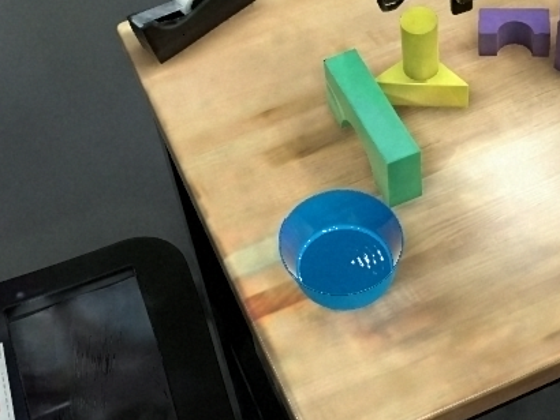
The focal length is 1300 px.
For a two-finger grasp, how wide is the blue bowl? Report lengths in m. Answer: Roughly 0.12m.
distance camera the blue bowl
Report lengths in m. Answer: Roughly 1.27m.
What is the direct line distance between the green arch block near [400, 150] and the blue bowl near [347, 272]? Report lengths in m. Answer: Roughly 0.13m.
